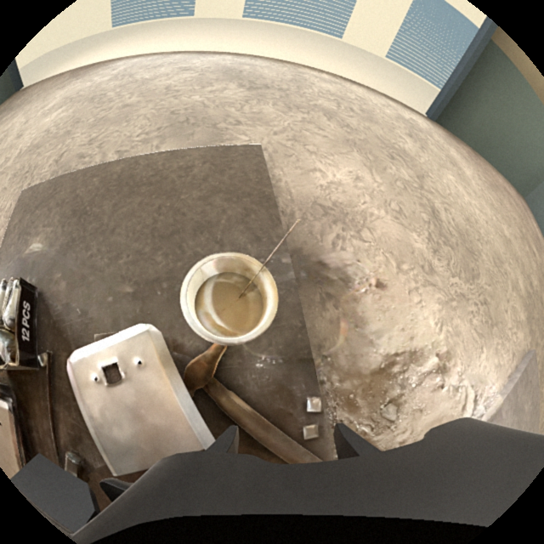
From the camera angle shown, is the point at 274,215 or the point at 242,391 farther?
the point at 274,215

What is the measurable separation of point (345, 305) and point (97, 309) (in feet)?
1.421

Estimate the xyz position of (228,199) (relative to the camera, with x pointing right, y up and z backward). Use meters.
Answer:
(-0.083, 0.137, -0.416)

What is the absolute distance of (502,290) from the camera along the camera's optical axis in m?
0.573

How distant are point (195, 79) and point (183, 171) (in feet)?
2.344

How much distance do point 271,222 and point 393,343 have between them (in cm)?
33.8

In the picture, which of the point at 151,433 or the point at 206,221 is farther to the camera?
the point at 206,221

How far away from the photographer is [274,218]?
418 mm

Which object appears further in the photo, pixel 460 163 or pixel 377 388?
pixel 460 163

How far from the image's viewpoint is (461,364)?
16.19 inches

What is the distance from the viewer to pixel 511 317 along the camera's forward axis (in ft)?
1.741

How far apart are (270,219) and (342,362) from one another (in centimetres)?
28.8

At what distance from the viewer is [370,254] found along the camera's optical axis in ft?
1.574

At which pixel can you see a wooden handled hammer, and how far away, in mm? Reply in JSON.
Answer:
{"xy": [204, 376], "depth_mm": 261}

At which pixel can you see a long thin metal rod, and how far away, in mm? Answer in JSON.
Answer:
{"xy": [48, 352], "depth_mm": 224}

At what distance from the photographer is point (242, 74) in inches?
31.90

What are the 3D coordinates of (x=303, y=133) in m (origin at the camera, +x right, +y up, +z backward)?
(0.098, 0.438, -0.632)

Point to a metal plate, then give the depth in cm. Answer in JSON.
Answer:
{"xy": [148, 428], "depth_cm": 18.7}

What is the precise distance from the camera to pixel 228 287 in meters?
0.294

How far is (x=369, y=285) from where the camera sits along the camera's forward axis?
448 mm

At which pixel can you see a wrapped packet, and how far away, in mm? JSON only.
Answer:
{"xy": [15, 283], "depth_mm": 208}
